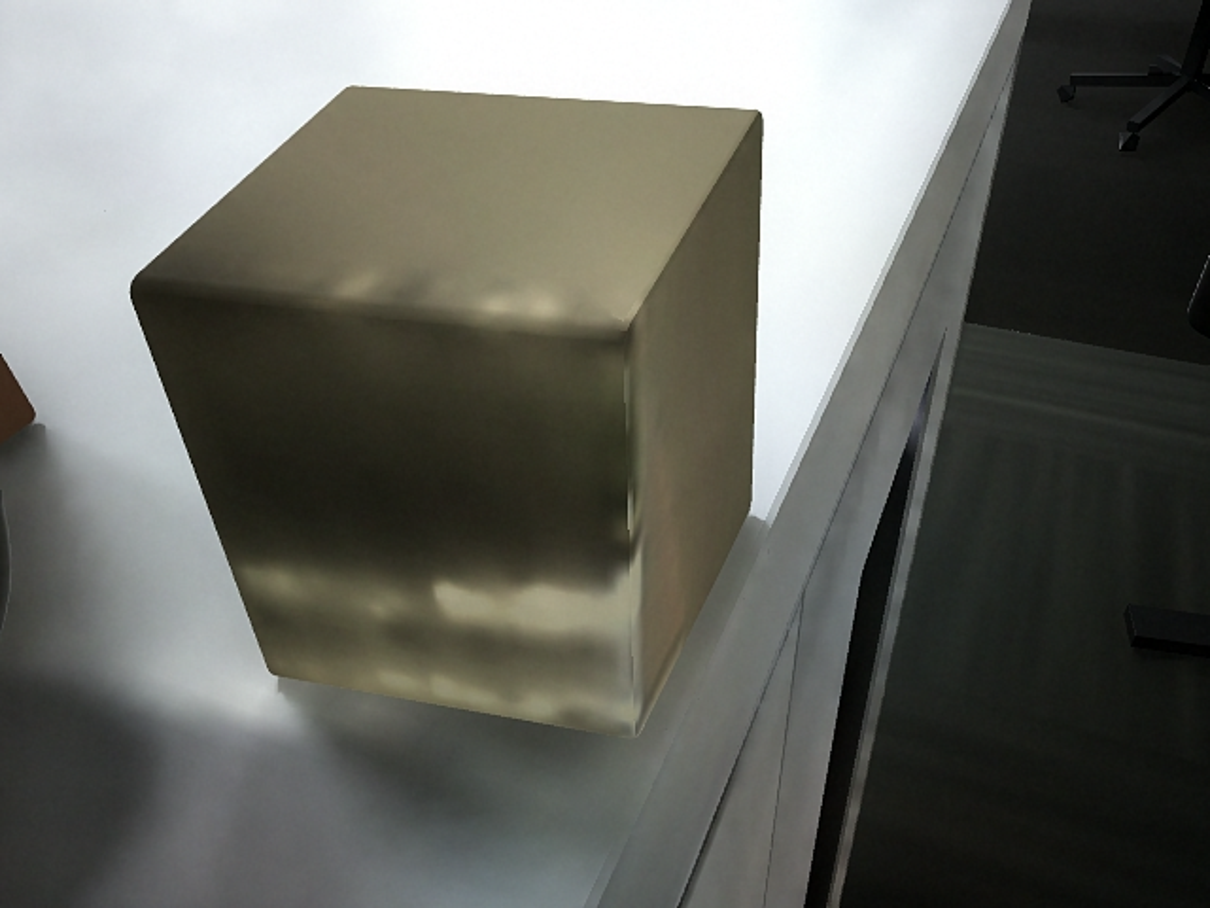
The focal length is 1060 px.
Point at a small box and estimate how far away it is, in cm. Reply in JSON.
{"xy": [445, 275], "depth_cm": 12.1}
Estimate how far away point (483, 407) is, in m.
0.123
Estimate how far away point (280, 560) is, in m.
0.150
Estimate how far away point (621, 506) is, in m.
0.128
